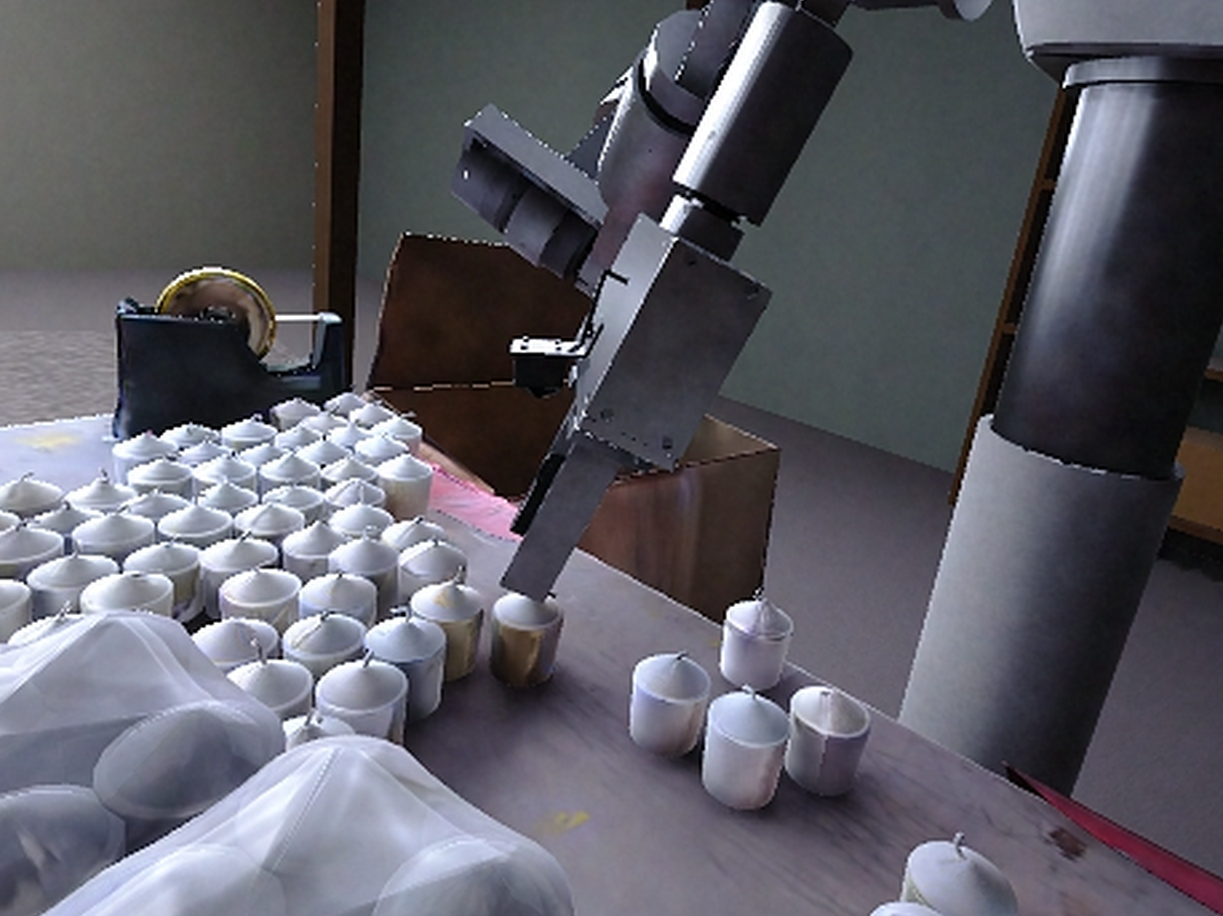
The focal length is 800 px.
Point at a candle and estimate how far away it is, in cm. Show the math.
Pixel: (535, 644)
Opposite edges: (492, 639), (557, 639)
Apparent size = 557 - 492 = 65 px
True size ≈ 3.4 cm
Depth = focal length × true size / apparent size = 800 × 3.4 / 65 = 41.8 cm
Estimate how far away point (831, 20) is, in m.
0.34
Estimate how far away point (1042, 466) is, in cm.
62.0
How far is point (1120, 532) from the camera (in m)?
0.61
